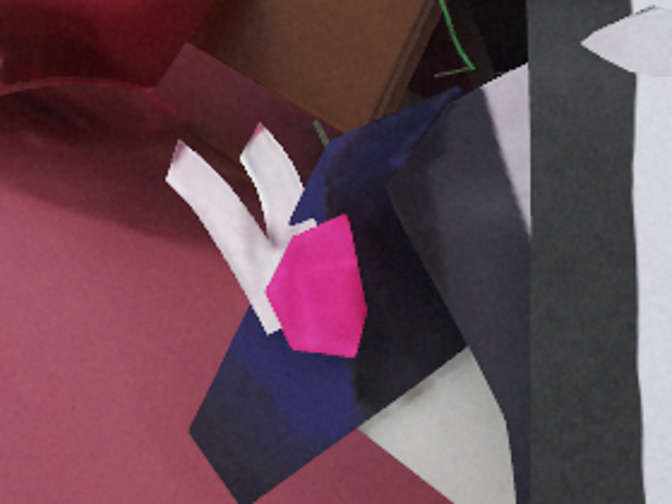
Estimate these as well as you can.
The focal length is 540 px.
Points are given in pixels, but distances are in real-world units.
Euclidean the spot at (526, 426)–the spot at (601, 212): 44 millimeters
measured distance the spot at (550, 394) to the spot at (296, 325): 60 millimeters
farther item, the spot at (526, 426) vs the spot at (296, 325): the spot at (296, 325)
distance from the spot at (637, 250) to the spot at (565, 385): 28 millimeters
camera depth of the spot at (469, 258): 106 millimeters
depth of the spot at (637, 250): 86 millimeters
